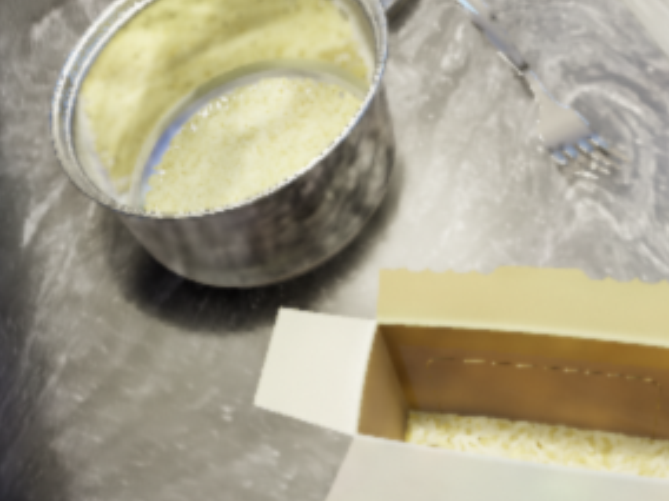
Which is at less depth: the silver fork seen at (571, 130) or the open carton box seen at (434, 368)? the open carton box
As seen in the photo, which lies farther from the camera: the spot at pixel (656, 492) or the spot at pixel (646, 137)? the spot at pixel (646, 137)
How far are the silver saucepan seen at (208, 48) and the open carton box seen at (434, 368) from each other? Report lengths in inches. about 10.9in
Between the silver fork seen at (571, 130) and the spot at pixel (74, 426), what's the distance? Report lengths in inches. about 12.2in
Depth reading at the silver saucepan seen at (208, 48)? Report lengths in inches. about 21.4in
